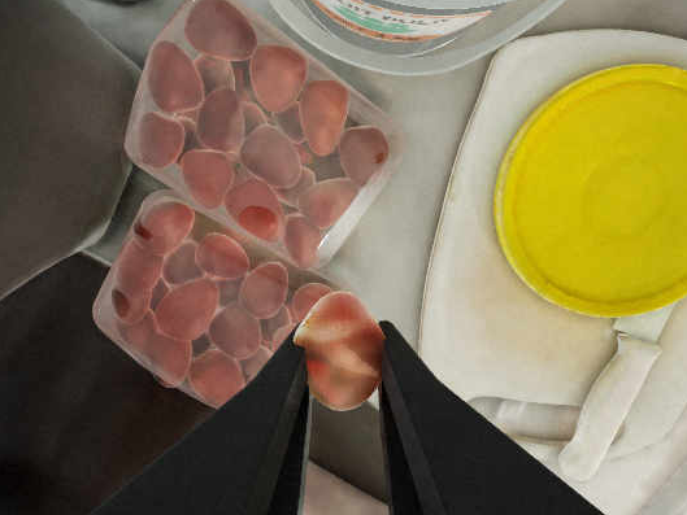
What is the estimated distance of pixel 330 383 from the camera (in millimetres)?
99

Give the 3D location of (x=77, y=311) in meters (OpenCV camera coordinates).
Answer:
(-0.195, 0.040, 0.331)

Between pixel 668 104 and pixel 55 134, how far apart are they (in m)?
0.339

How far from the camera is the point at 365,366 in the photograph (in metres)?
0.099

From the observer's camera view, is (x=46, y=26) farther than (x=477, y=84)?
No

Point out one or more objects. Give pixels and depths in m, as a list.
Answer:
- clear plastic tub (383, 49): 0.264 m
- white handled knife (621, 369): 0.318 m
- strawberry pack (290, 129): 0.246 m
- yellow lid (639, 217): 0.294 m

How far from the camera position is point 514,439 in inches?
13.92

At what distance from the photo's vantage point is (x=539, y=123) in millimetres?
280

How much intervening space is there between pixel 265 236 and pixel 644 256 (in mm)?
253

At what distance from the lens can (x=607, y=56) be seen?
0.913 feet

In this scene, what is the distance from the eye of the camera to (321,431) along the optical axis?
35.7 centimetres

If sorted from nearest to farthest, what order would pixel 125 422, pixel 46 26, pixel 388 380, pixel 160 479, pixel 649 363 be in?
pixel 160 479, pixel 388 380, pixel 46 26, pixel 649 363, pixel 125 422

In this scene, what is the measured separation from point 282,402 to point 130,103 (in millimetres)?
242

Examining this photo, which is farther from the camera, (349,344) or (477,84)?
(477,84)

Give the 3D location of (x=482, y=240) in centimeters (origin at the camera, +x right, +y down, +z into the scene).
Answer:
(9.7, -1.2, 31.0)

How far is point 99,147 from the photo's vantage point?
0.244 meters

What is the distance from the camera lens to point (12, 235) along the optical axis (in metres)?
0.197

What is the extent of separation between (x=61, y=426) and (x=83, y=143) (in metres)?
0.249
